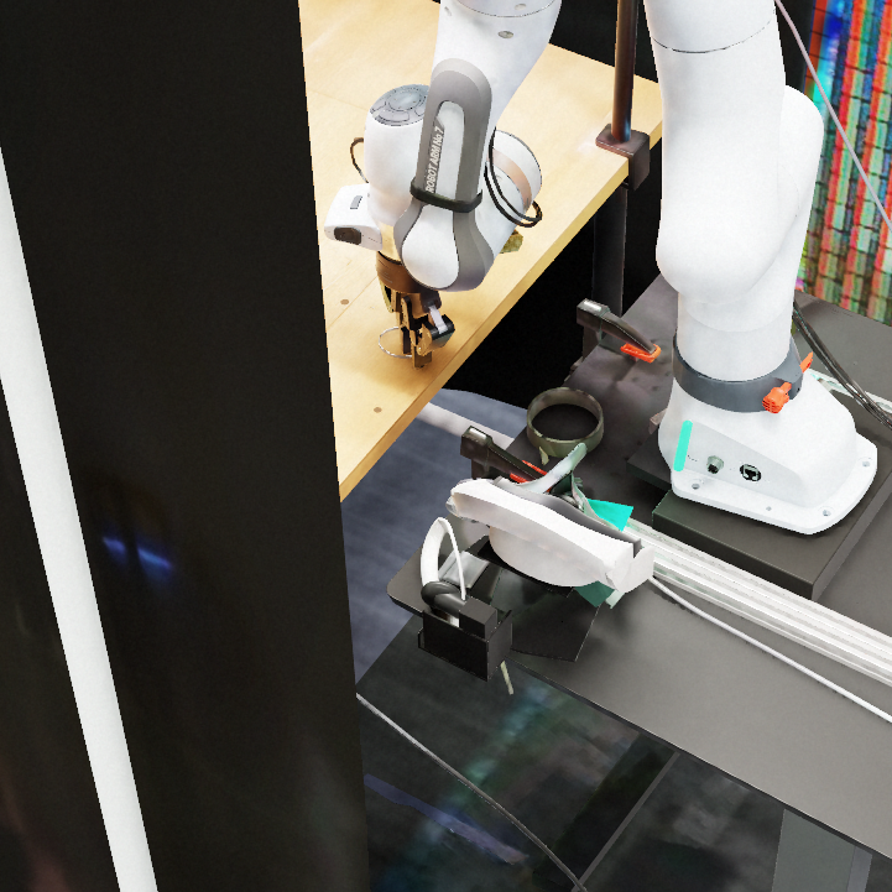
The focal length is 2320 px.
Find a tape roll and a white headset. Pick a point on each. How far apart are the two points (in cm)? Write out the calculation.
Tape roll: pixel (536, 437), depth: about 245.2 cm
White headset: pixel (527, 546), depth: about 219.8 cm
Difference across the image: about 11.0 cm
Depth difference = 245.2 - 219.8 = 25.4 cm
Total distance = sqrt(difference across the image^2 + depth difference^2) = sqrt(11.0^2 + 25.4^2) = 27.7 cm
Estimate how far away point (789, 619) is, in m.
2.277
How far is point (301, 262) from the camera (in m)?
1.451
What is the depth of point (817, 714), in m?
2.223
